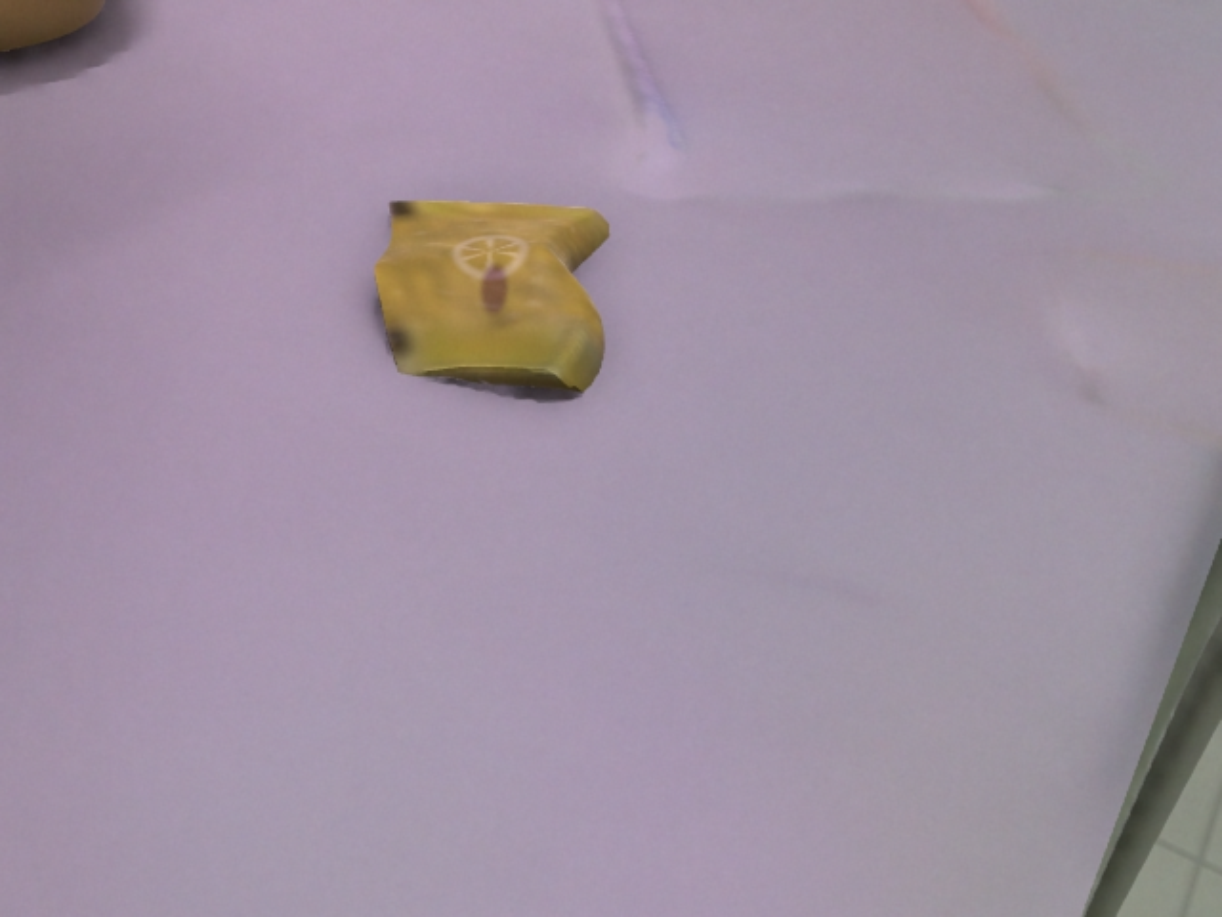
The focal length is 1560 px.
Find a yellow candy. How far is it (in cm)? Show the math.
Pixel: (449, 287)
Edges: (376, 287), (591, 300)
Apparent size = √((591 − 376)² + (300 − 287)²) = 215 px
True size ≈ 3.6 cm
Distance from the camera = focal length × true size ÷ apparent size = 1560 × 3.6 ÷ 215 = 26.1 cm
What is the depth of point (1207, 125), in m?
0.396
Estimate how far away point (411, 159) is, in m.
0.314
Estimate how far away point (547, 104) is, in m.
0.346
